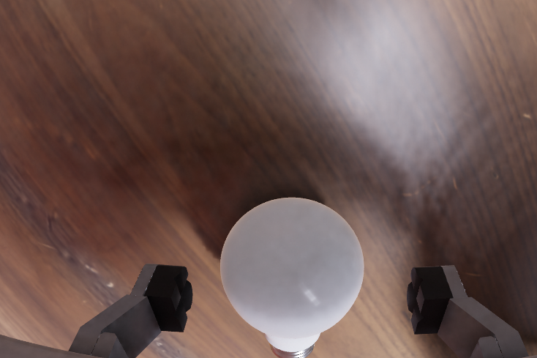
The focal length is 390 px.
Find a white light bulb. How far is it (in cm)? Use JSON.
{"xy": [293, 298], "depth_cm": 13.1}
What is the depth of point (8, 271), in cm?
17.7
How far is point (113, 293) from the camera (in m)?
0.190
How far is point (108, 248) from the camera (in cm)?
17.9
